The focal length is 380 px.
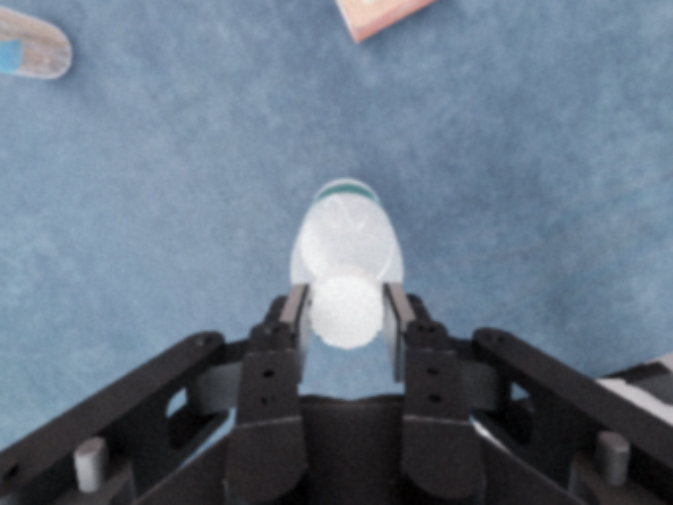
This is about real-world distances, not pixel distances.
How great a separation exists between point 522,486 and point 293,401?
0.042 metres

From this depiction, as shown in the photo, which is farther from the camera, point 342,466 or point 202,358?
point 202,358

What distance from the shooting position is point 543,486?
66 mm

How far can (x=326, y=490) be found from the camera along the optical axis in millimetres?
66

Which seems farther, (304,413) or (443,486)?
(304,413)

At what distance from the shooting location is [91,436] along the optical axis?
7.8 cm

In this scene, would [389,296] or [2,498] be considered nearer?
[2,498]

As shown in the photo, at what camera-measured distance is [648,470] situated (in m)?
0.071

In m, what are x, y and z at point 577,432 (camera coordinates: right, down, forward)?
(0.051, 0.037, 0.083)

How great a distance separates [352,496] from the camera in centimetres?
6.5

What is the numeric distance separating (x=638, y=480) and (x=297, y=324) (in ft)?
0.285

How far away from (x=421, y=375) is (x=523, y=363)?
1.22 inches

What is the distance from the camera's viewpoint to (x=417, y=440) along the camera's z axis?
6.4 cm

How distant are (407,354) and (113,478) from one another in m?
0.064

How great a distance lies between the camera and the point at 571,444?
3.35 inches

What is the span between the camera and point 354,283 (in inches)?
5.76

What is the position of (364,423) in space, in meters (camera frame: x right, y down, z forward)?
(0.006, 0.034, 0.081)
